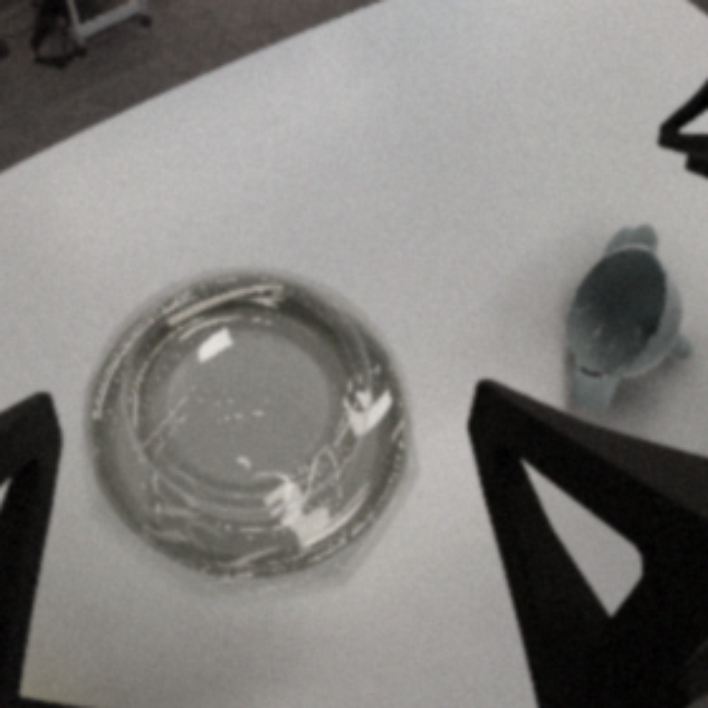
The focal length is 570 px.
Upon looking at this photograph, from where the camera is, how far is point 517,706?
0.270 m

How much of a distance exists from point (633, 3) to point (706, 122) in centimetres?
19.6

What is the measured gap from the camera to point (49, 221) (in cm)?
32.6

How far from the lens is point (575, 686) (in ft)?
0.273

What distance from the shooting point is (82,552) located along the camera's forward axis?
0.265 meters

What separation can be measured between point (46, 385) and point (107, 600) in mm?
126

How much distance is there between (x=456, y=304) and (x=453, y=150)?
0.416 ft

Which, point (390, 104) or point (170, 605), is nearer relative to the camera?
point (170, 605)

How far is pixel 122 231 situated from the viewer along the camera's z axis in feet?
1.090

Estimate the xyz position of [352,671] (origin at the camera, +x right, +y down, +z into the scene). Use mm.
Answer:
(6, 167, 268)

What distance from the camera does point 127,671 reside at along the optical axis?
249mm

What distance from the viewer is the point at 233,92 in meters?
0.387

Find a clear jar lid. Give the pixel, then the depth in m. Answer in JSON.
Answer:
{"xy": [221, 474], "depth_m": 0.123}

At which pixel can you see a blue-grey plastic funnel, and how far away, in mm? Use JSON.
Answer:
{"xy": [630, 317], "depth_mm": 349}

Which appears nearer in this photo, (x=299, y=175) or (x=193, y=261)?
(x=193, y=261)

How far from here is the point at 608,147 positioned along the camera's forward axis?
0.424 meters

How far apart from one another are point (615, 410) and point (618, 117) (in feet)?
0.884

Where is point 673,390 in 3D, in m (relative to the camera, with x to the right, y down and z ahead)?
(0.217, 0.038, 0.351)
